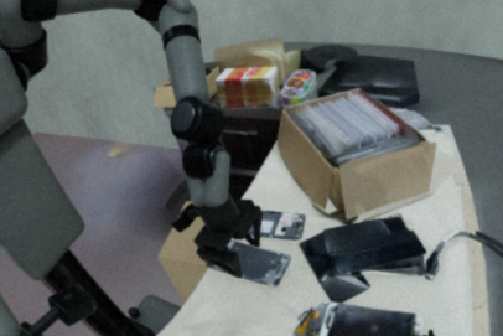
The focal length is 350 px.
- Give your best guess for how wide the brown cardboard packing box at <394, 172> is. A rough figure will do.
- 0.29 metres
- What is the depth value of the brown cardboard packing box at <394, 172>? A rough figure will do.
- 0.66 metres
